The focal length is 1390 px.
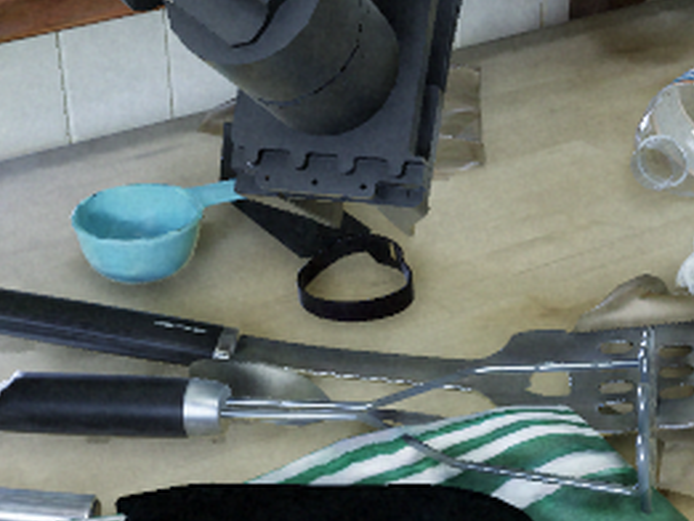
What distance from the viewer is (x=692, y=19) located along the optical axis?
109.6 cm

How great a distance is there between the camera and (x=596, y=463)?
0.548 metres

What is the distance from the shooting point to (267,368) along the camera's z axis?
645mm

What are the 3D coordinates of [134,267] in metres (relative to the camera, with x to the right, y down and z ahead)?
(-0.111, 0.003, 0.725)

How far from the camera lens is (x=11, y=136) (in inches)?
37.68

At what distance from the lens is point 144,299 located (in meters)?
0.728

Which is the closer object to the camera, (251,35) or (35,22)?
(251,35)

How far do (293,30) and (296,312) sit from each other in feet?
0.904

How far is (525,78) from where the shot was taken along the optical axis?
39.33 inches

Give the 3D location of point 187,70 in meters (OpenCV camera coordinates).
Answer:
(-0.116, -0.138, 1.011)

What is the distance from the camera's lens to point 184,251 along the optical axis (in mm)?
736

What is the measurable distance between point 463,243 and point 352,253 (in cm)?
6.7

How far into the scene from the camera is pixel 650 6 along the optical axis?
112.8 centimetres

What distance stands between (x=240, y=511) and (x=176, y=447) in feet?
0.286

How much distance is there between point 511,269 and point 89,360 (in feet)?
0.750

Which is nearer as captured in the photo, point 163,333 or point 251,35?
point 251,35

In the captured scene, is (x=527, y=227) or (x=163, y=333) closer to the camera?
(x=163, y=333)
